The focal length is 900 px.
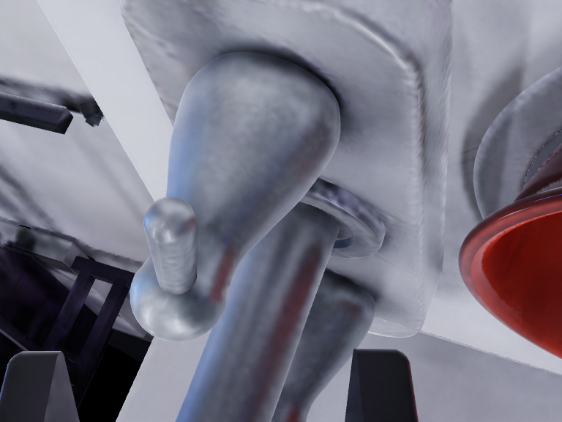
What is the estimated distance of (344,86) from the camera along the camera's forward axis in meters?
0.158

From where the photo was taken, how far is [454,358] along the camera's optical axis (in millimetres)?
315

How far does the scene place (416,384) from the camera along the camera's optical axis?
0.313m

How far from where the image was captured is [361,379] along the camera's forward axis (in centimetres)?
10.8

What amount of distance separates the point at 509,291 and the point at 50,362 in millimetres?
136

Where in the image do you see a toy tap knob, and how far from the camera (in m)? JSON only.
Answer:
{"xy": [197, 245], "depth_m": 0.148}

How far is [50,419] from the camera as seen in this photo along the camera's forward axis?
106 mm

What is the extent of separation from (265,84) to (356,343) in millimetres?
111

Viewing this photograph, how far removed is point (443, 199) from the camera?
8.58 inches

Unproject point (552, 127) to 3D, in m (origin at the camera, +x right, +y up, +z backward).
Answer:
(0.053, 0.016, -0.177)

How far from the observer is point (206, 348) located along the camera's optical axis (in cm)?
19.6

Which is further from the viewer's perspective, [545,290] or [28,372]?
[545,290]

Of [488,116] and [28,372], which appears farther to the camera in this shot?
[488,116]

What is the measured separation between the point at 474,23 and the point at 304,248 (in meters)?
0.065

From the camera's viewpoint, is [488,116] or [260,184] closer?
[260,184]

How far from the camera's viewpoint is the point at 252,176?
15.0 cm

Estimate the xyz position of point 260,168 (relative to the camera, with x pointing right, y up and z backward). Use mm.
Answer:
(-3, 7, -151)

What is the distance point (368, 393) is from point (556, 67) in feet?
0.268
